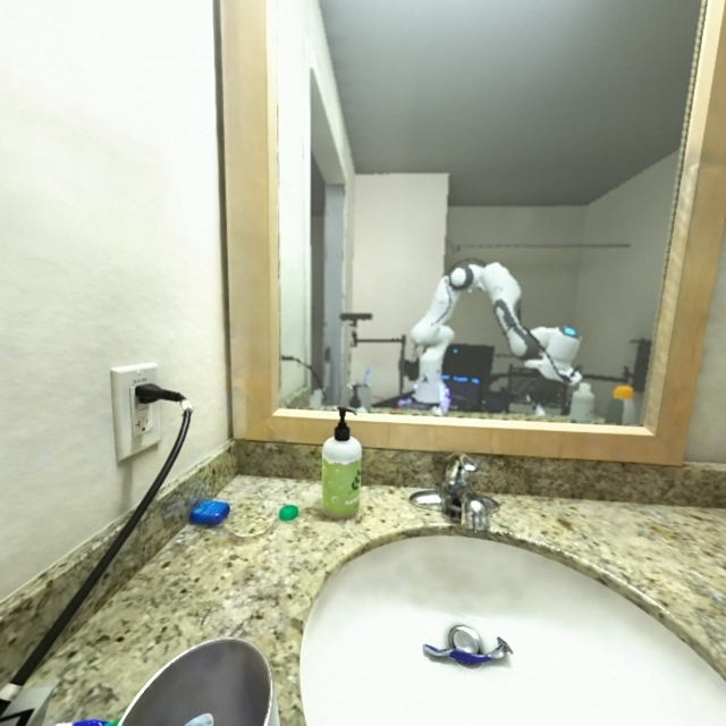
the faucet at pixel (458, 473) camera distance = 490mm
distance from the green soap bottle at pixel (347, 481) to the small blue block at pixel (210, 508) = 226mm
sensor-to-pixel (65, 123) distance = 287mm
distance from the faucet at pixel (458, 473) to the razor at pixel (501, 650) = 240mm
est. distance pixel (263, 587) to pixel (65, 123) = 545mm
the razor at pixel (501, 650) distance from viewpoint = 415mm
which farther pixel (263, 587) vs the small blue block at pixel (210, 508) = the small blue block at pixel (210, 508)
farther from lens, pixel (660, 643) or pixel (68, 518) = pixel (660, 643)
